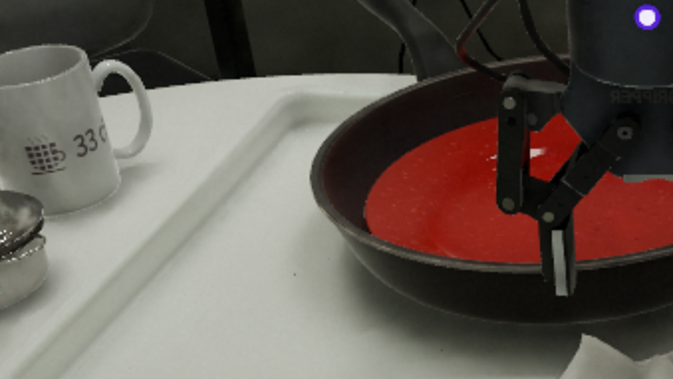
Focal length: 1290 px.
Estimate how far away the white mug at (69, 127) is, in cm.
92.9
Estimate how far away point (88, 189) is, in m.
0.91
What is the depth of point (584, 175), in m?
0.56
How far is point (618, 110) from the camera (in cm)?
54.4
